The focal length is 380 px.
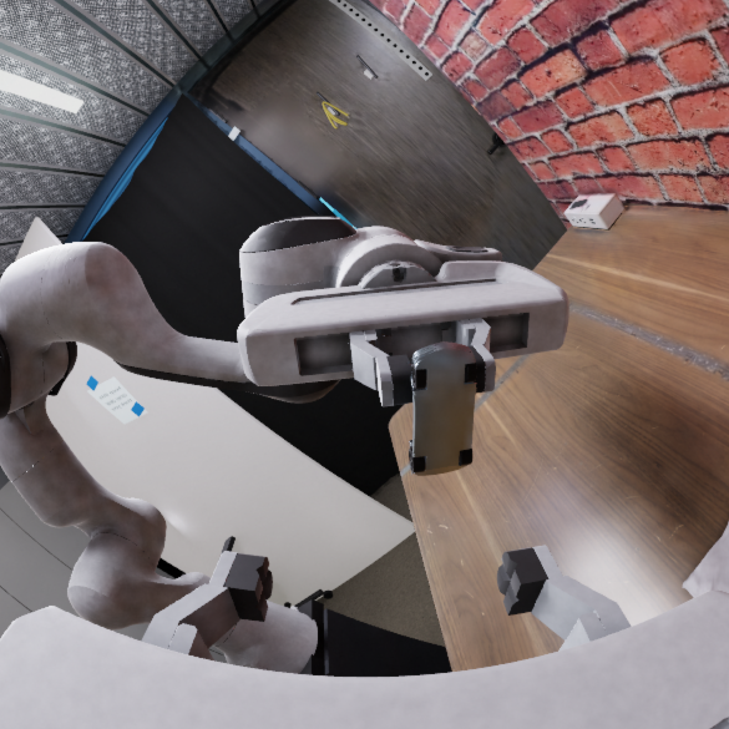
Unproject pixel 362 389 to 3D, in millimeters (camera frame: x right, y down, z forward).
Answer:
(-14, 136, 2081)

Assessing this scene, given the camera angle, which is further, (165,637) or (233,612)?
(233,612)

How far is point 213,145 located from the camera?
4.965 ft

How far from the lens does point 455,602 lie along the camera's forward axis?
0.429 meters

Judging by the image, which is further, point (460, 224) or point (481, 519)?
point (460, 224)

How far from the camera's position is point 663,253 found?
0.480m

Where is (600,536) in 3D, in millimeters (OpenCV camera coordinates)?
(255, 197, 337)

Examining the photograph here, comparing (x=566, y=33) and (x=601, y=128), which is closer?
(x=566, y=33)

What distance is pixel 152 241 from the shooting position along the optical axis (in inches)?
64.74

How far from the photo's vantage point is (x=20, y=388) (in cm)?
31.6

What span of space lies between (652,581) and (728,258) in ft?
1.445

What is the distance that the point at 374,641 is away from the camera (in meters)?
0.608

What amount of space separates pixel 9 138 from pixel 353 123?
60.83 inches

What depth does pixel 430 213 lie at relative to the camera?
5.980 feet

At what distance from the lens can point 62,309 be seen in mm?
290

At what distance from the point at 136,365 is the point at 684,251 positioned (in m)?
0.773

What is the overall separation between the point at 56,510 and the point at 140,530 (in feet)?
0.456
